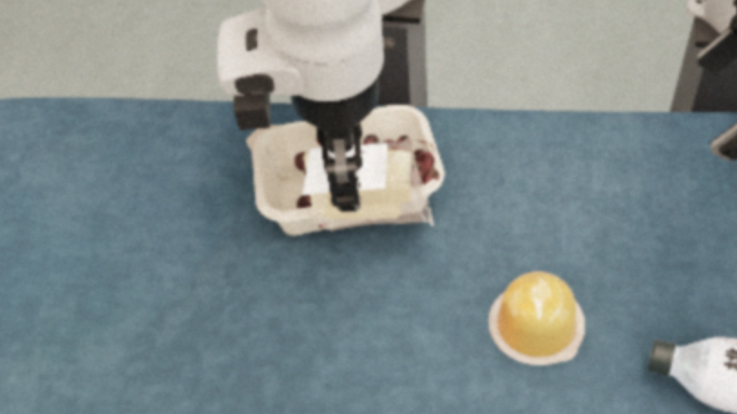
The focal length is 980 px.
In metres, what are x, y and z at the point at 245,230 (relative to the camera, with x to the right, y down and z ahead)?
(-0.126, 0.024, 1.016)

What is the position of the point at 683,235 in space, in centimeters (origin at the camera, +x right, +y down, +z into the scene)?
(32.1, 2.9, 97.4)

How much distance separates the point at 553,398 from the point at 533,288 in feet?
0.335

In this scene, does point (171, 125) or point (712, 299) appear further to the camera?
point (171, 125)

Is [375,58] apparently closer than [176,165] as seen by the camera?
Yes

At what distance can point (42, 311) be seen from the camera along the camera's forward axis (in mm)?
971

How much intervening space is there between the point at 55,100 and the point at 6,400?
0.383m

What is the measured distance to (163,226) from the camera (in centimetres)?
102.6

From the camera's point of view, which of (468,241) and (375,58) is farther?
(468,241)

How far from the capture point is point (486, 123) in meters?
1.086

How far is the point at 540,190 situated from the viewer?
1022mm

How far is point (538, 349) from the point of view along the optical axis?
891 mm

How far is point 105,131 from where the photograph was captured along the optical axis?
1.116m

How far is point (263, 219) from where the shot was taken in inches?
40.29

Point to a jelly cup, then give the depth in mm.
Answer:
(518,313), 877 mm

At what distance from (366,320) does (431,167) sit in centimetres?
16.6

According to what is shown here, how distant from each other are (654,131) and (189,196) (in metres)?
0.511

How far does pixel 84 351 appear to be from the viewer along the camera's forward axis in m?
0.940
